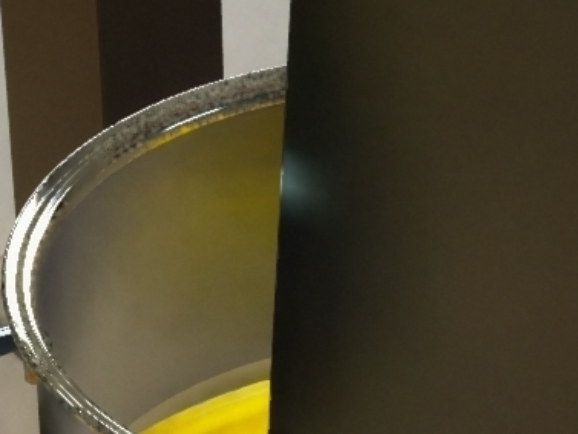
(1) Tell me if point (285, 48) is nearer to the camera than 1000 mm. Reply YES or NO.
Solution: NO
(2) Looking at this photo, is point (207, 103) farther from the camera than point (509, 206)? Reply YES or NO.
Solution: YES
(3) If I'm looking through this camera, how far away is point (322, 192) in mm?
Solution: 310 mm
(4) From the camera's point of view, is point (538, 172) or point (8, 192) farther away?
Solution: point (8, 192)
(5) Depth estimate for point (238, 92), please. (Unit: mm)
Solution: 495 mm
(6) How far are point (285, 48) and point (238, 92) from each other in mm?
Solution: 1466 mm
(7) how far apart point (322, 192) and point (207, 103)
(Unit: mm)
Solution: 184 mm
